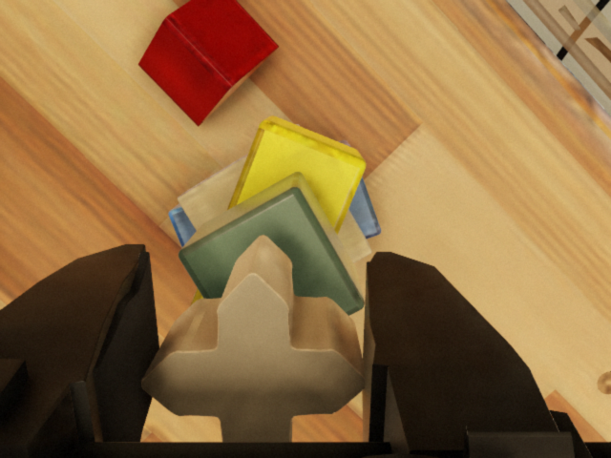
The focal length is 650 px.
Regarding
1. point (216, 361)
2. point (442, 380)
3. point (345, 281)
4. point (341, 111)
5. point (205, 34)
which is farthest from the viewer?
point (341, 111)

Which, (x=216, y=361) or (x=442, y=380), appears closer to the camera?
(x=442, y=380)

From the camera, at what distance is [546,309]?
23.9 centimetres

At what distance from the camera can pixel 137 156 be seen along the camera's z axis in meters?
0.228

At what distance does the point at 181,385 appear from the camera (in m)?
0.096

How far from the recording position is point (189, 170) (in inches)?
9.02

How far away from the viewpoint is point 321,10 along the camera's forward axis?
0.218m

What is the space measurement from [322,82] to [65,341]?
16.2 cm

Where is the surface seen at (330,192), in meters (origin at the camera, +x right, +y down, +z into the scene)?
(0.006, -0.009, 0.161)

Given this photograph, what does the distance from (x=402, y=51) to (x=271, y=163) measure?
0.280ft

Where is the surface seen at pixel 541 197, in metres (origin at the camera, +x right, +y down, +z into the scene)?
(0.083, -0.011, 0.230)

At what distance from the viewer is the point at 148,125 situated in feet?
0.741

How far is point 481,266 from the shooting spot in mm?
236

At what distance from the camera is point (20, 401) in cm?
6.8

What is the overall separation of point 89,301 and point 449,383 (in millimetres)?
47

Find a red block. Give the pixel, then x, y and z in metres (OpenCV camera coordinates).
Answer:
(193, 54), at (-0.035, -0.054, 0.203)
